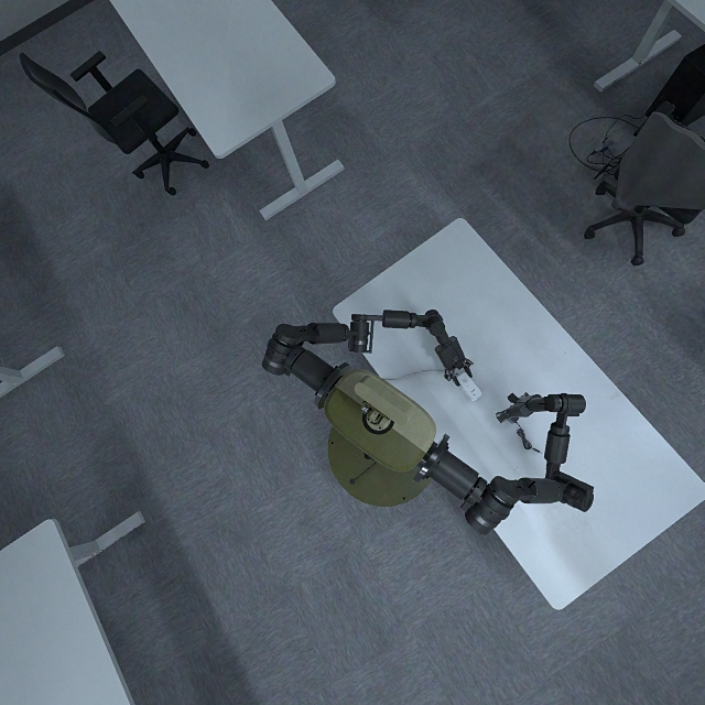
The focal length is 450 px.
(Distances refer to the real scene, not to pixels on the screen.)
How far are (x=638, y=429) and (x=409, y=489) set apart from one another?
3.342 feet

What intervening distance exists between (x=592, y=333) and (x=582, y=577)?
1.435m

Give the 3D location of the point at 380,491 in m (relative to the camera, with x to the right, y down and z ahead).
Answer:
(0.138, 0.685, 2.206)

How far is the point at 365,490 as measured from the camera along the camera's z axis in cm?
221.6

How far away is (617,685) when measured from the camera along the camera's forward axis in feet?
7.251

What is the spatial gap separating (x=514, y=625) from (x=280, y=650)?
125.1cm

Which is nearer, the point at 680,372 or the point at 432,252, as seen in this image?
the point at 432,252

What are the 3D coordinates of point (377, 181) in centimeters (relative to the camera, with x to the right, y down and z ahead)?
(16.6, -114.8, 300.9)

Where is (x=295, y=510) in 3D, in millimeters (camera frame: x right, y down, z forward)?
(-326, 910, 2583)

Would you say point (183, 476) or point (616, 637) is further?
point (183, 476)

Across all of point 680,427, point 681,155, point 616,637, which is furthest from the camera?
point 680,427

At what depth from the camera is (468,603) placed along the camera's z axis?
2.370 meters

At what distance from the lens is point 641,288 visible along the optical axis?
2.639 m

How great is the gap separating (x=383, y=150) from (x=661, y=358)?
2147mm

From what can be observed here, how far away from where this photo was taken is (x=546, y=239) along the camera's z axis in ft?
9.105

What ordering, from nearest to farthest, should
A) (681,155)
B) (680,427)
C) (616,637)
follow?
1. (681,155)
2. (616,637)
3. (680,427)

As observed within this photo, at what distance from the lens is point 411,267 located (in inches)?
80.80

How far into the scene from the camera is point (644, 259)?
267.5 centimetres

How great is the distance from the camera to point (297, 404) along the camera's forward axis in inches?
107.23

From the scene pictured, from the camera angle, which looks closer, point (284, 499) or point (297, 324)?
point (284, 499)

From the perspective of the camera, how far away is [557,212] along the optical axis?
2.808 meters

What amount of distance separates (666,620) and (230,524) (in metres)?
2.335

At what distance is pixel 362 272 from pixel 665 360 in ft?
5.973
